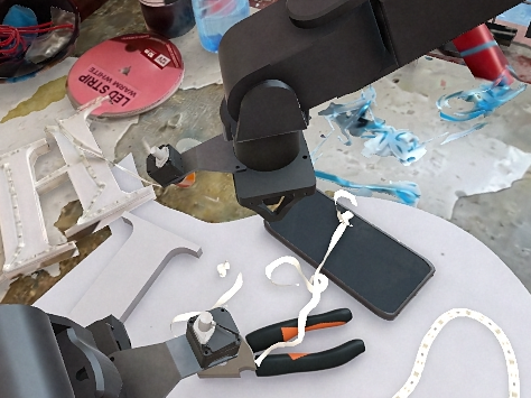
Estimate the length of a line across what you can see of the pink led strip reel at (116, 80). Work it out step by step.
True size ≈ 17.9 cm
Edges: (67, 97), (182, 59)
Apparent size = sqrt((182 - 67)^2 + (97 - 59)^2) = 121 px
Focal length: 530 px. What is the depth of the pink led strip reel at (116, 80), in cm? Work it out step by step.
Depth = focal length * true size / apparent size = 530 * 17.9 / 121 = 78.4 cm
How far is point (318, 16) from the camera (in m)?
0.34
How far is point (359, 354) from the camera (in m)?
0.50
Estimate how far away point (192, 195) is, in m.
0.66
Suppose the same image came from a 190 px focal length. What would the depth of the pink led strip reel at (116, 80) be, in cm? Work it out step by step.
Depth = focal length * true size / apparent size = 190 * 17.9 / 121 = 28.1 cm
